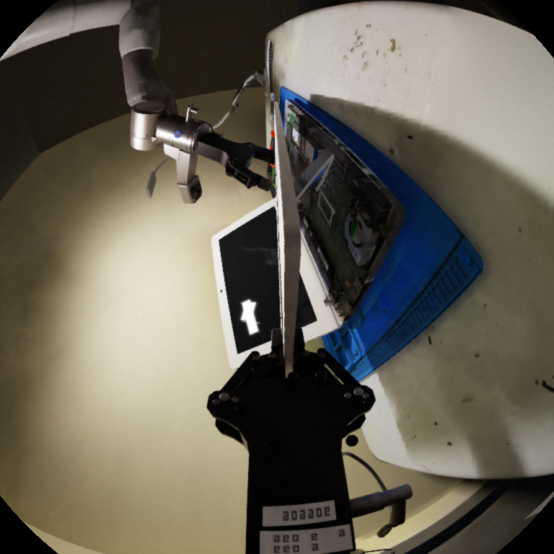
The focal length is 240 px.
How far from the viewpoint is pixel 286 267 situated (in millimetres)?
85

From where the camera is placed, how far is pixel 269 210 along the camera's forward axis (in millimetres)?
475

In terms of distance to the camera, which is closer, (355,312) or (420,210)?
(420,210)

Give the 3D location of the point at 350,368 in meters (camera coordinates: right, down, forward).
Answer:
(0.112, 0.141, 0.343)

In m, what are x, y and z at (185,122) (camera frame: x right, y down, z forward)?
(-0.152, -0.258, 0.329)

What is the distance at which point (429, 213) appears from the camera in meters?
0.142

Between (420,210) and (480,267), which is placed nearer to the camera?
(480,267)

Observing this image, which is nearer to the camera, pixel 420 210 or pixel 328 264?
pixel 420 210

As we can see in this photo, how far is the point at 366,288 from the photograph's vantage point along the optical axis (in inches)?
9.41

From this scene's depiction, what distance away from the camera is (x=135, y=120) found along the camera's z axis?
0.309 meters

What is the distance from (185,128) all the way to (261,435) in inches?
16.49

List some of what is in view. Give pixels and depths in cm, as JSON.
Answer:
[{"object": "white keyboard top case", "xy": [286, 207], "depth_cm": 8.5}]

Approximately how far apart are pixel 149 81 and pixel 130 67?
58 millimetres

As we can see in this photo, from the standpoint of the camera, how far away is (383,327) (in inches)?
9.26

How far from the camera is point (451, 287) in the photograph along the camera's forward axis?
0.133 m

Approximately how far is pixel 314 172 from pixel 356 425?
184 millimetres

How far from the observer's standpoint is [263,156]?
40.0 cm

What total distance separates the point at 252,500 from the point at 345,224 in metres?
0.245
